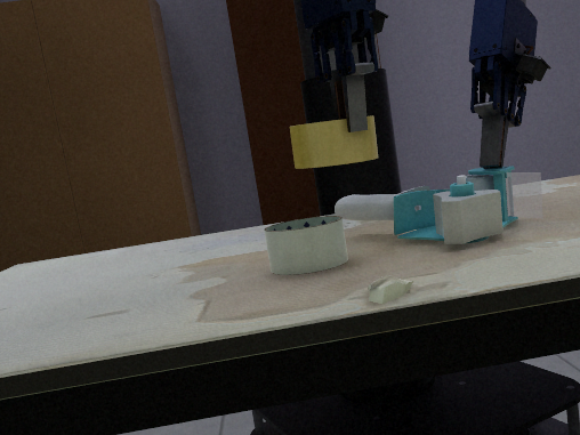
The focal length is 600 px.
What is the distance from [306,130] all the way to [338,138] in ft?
0.118

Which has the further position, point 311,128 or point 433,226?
point 433,226

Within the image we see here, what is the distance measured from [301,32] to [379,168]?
27.6 centimetres

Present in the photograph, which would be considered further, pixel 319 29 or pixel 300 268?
pixel 319 29

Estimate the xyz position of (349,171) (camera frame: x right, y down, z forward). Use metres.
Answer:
(0.105, -0.080, 1.038)

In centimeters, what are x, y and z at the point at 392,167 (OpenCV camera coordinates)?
(18.4, -9.0, 106.2)

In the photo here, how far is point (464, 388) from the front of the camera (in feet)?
3.519

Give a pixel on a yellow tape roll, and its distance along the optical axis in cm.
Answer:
[329,146], 63.0 cm

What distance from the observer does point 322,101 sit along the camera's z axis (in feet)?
3.405

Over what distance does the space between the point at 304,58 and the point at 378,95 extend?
15.0cm

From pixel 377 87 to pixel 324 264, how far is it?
0.548 m

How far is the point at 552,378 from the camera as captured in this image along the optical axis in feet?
3.452

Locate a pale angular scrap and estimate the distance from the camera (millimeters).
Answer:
(381, 286), 443 millimeters

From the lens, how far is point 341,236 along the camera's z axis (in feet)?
1.946

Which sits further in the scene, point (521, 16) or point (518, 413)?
point (518, 413)

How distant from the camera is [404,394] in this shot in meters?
1.067

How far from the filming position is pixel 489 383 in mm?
1078

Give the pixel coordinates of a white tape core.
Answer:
[317,240]

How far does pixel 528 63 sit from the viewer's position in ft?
2.115

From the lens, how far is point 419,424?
97.0 centimetres
